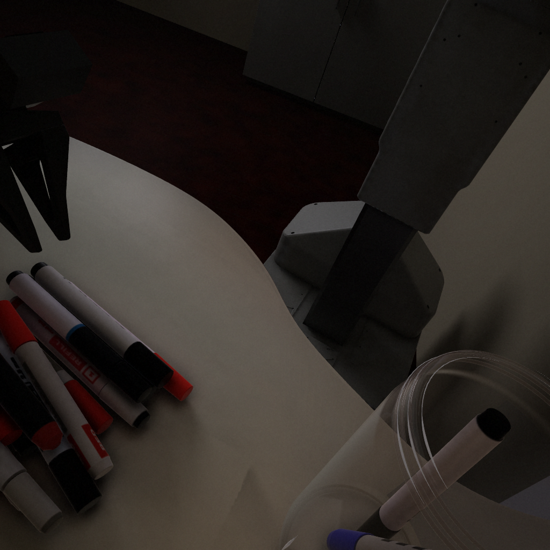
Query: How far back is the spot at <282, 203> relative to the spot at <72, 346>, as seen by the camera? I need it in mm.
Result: about 1715 millimeters
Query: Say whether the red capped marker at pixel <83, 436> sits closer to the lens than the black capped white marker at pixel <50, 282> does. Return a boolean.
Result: true
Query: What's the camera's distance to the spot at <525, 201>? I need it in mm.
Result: about 1291 millimeters
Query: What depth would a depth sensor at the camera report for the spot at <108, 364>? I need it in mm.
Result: about 313 millimeters
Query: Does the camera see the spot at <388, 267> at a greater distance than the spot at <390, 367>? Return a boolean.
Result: false
